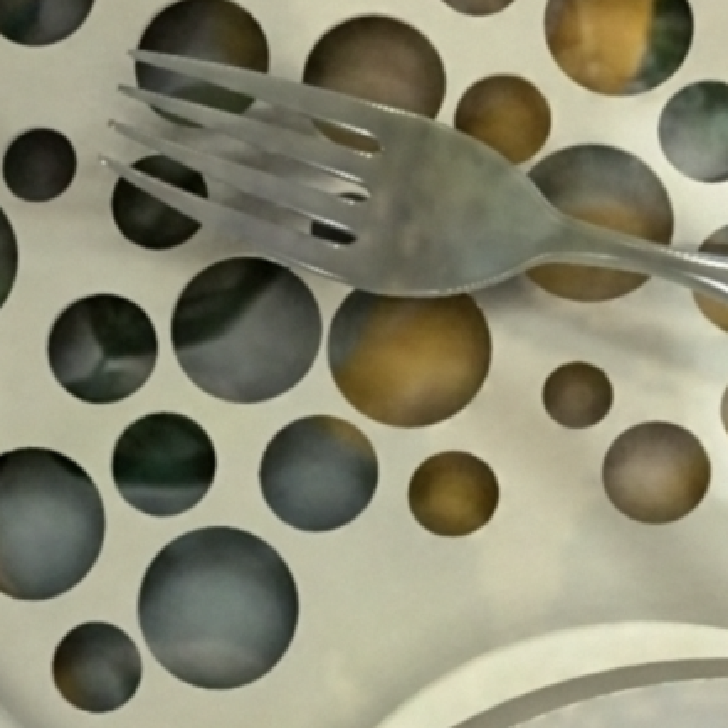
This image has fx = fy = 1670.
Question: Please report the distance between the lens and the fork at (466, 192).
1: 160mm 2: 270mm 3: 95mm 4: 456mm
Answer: 2

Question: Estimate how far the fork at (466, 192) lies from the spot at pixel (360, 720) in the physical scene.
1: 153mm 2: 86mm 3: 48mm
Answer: 2

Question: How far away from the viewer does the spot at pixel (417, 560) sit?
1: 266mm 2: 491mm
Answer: 1

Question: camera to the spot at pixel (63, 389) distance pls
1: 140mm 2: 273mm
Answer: 2

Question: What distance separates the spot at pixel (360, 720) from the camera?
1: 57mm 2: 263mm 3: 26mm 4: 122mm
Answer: 2

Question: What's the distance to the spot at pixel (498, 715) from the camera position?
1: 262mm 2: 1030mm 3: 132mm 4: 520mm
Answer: 1

